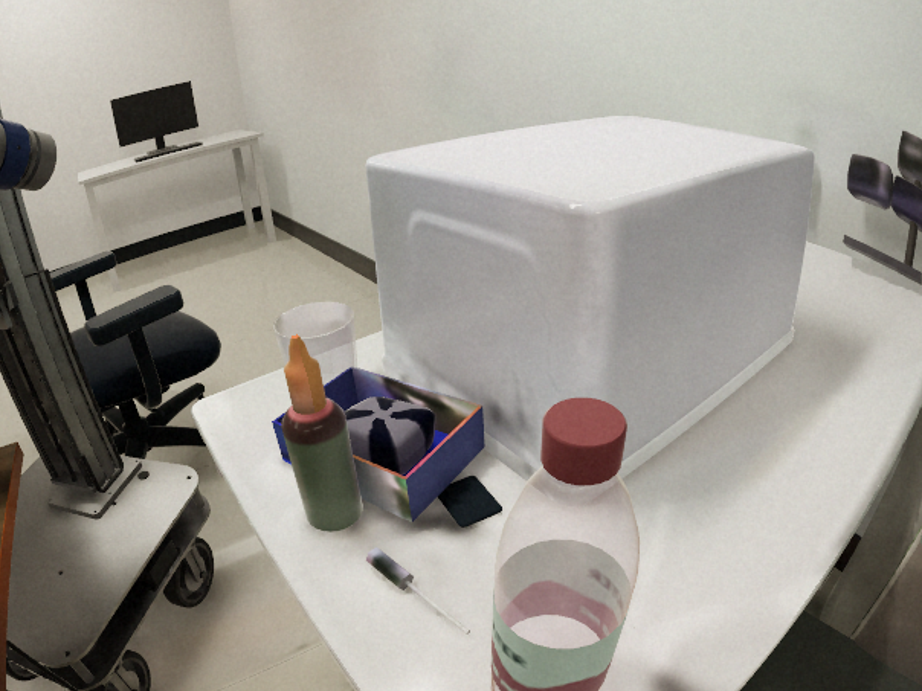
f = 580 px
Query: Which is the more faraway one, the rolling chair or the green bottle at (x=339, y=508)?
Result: the rolling chair
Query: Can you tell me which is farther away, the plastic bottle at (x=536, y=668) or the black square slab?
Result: the black square slab
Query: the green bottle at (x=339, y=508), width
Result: about 4.9 cm
